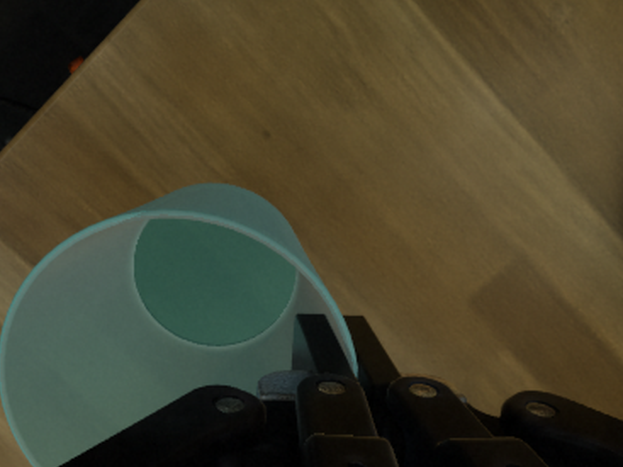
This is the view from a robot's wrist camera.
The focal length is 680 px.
the spot at [382, 22] z-depth: 8.9 in
the spot at [241, 179] depth value: 9.4 in
the spot at [523, 247] camera range: 9.8 in
the spot at [360, 172] range from camera: 9.4 in
the spot at [447, 294] depth: 9.9 in
camera depth of the spot at [469, 123]: 9.3 in
the spot at [197, 162] observed depth: 9.3 in
